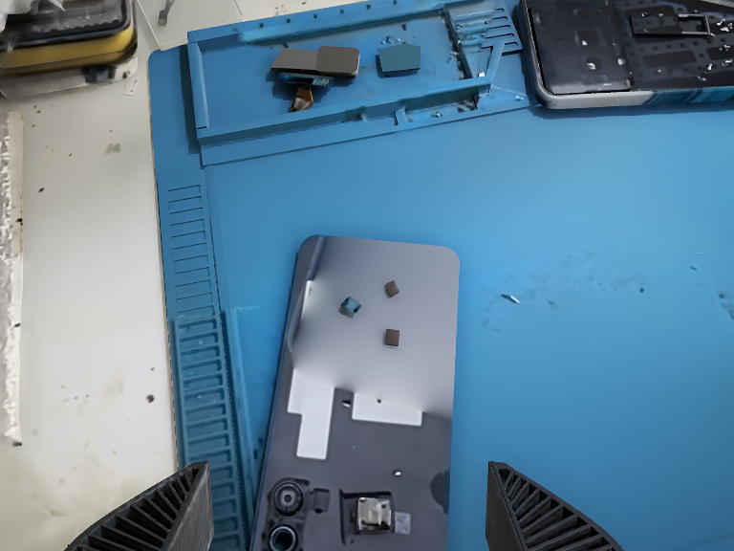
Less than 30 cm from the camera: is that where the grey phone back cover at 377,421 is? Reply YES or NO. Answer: YES
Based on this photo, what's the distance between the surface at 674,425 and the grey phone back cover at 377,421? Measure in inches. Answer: about 4.7 in
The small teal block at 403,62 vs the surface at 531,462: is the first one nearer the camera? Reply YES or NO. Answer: NO
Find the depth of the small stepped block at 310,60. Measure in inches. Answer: about 11.4 in
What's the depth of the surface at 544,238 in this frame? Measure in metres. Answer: about 0.256 m
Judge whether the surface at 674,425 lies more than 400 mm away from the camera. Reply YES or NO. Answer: NO
